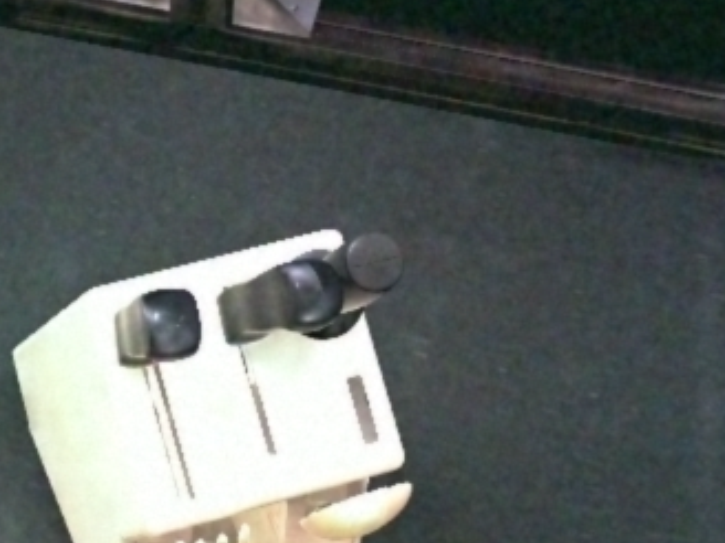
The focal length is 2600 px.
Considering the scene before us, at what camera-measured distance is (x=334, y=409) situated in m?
0.673

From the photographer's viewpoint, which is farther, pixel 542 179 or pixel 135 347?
pixel 542 179

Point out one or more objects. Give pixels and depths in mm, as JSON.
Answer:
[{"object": "black handled knife", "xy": [140, 323], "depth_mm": 622}, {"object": "spoon", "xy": [376, 510], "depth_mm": 673}]

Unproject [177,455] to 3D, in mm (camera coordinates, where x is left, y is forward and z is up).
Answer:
(47, 659, -47)

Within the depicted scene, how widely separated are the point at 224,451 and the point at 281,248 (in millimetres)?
55

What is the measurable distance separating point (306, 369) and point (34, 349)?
0.111 m

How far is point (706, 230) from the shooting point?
0.872 m

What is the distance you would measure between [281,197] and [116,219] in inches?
2.21

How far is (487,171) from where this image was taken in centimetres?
88.1

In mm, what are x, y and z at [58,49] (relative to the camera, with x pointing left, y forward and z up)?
(106, 902, 77)

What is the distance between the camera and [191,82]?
89.7 centimetres

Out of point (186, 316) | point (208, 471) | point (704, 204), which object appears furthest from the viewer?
point (704, 204)

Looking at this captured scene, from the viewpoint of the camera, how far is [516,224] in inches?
34.14

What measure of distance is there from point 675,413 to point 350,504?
7.21 inches

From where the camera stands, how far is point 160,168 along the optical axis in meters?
0.871

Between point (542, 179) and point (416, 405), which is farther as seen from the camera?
point (542, 179)

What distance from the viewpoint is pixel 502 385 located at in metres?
0.824

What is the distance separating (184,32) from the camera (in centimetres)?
89.2
